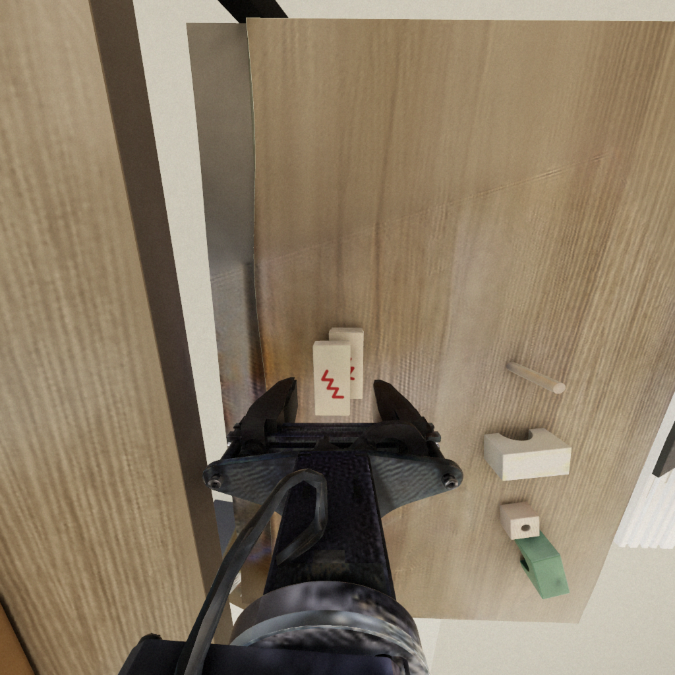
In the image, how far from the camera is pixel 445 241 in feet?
0.61

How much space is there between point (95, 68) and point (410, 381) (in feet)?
0.79

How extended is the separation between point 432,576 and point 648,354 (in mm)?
349

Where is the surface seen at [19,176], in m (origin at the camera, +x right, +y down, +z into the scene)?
(-0.095, -0.048, 0.064)

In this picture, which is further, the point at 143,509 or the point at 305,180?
the point at 305,180

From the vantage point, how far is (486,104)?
163 mm

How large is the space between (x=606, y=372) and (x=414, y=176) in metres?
0.26

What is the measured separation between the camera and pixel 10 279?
0.231 ft

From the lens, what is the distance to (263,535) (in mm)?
270

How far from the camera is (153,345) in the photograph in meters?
0.07

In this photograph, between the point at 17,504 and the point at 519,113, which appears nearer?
the point at 17,504

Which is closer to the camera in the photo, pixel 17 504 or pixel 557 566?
pixel 17 504

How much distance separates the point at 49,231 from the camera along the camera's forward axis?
0.07 metres

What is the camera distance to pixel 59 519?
0.09m

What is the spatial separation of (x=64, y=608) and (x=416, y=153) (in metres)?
0.35

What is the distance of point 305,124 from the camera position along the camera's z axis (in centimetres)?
16.8

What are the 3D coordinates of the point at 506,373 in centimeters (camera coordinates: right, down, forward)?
(16.8, 3.6, 21.1)
